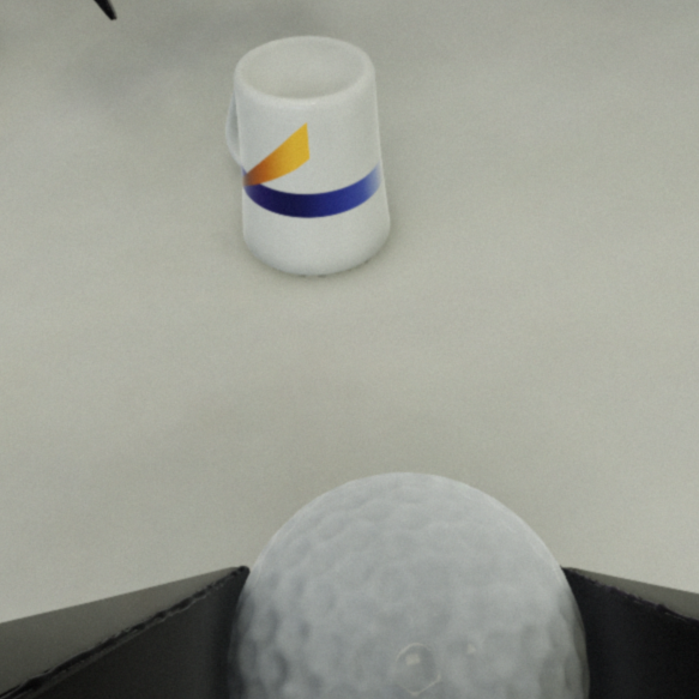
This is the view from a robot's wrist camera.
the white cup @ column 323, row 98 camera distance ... 12.6 in.
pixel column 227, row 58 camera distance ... 21.6 in.
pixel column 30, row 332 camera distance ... 14.5 in.
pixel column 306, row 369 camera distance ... 13.7 in.
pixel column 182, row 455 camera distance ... 12.6 in.
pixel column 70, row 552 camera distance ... 11.5 in.
